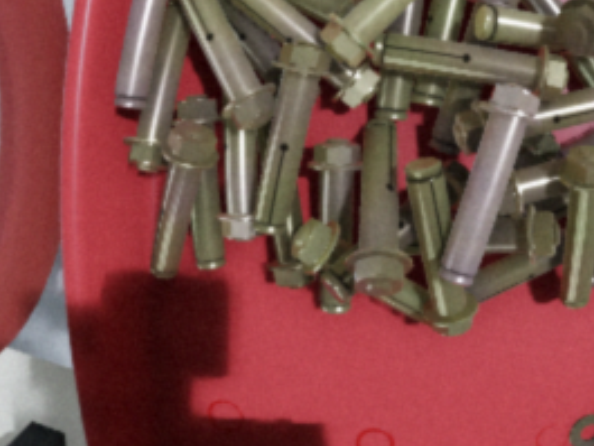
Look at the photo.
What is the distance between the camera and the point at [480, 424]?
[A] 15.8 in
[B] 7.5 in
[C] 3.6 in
B
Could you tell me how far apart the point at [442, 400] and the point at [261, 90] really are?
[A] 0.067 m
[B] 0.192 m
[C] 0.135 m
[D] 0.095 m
C
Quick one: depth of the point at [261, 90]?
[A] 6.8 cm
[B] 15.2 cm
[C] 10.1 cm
B
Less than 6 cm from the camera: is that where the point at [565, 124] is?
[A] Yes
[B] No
B
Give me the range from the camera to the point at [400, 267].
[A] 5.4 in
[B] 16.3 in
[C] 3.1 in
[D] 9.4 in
A
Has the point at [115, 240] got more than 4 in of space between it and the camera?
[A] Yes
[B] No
A
